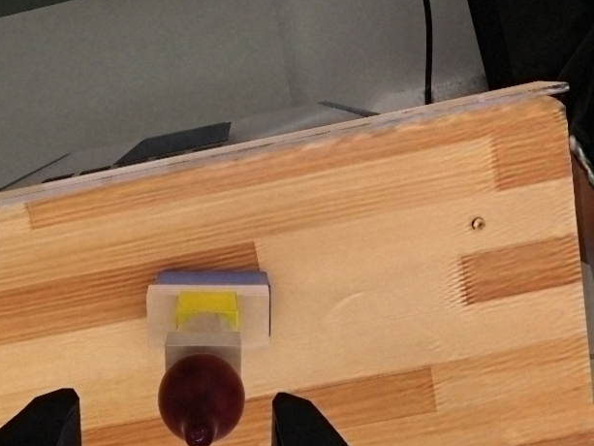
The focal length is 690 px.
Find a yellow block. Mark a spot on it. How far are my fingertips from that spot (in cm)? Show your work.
Where the fingertips would meet: pixel (176, 431), depth ≈ 18.9 cm
Yellow block: pixel (190, 304), depth ≈ 31.6 cm
Forward = object depth - fingertip depth = 31.6 - 18.9 = 12.7 cm
Right of the fingertips ≈ -0.2 cm
Down from the fingertips ≈ -2.1 cm
Straight-line distance = √(forward² + right² + down²) = √(12.7² + (-0.2)² + (-2.1)²) = 12.9 cm
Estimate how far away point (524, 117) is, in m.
0.362
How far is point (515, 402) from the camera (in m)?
0.397
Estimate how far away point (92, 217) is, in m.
0.374
